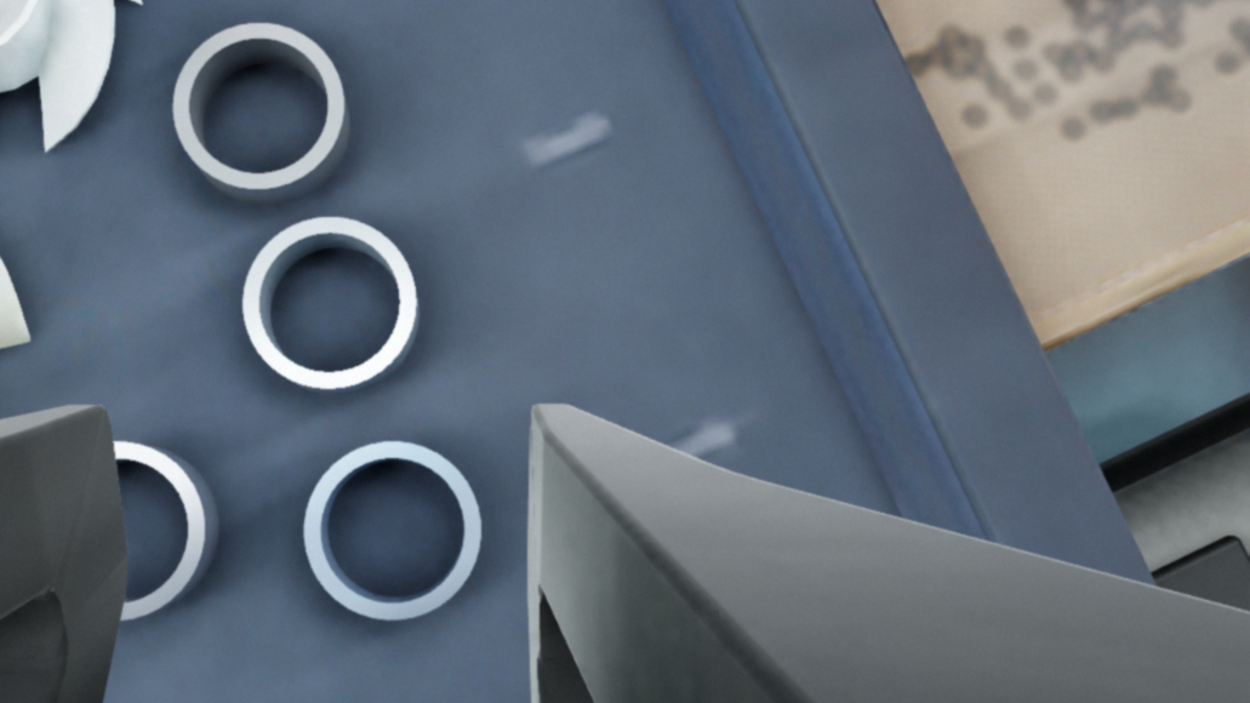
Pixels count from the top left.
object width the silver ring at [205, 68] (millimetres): 23
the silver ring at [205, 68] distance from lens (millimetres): 190
